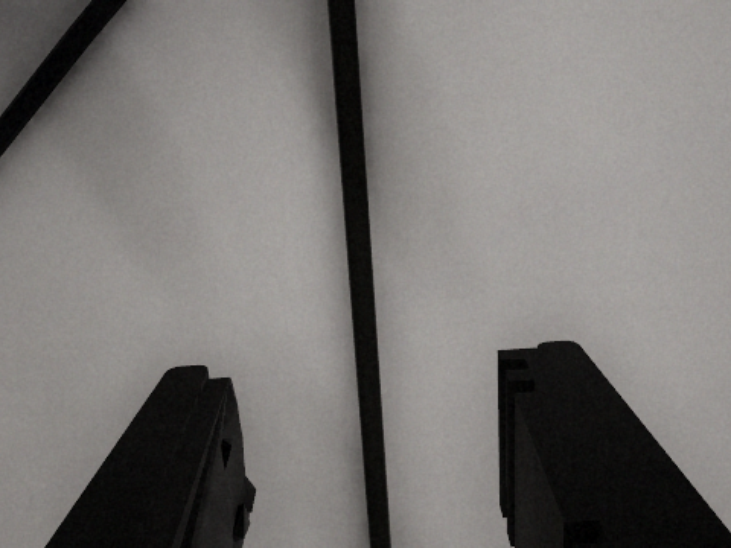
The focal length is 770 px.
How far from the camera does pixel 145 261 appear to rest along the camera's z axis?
0.096 metres

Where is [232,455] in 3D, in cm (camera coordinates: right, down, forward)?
(-1.1, 1.5, 6.5)

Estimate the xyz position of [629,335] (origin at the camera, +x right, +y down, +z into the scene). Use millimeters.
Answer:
(34, 8, 99)

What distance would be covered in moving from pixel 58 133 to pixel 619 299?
7.1cm

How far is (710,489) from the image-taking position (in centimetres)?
10.7

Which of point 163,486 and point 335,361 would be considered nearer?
point 163,486

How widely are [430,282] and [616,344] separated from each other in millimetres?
26

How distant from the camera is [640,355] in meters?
0.100

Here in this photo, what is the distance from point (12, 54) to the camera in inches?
3.45

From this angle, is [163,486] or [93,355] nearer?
[163,486]

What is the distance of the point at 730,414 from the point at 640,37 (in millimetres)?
52

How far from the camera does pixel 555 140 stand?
9.1 centimetres

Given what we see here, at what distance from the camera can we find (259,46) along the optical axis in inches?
3.44

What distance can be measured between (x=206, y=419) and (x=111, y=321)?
43 millimetres

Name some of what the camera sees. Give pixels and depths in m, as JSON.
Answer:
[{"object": "thin black cord", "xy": [52, 67], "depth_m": 0.085}]

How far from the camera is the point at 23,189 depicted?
0.093 metres

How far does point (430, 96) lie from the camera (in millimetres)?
89
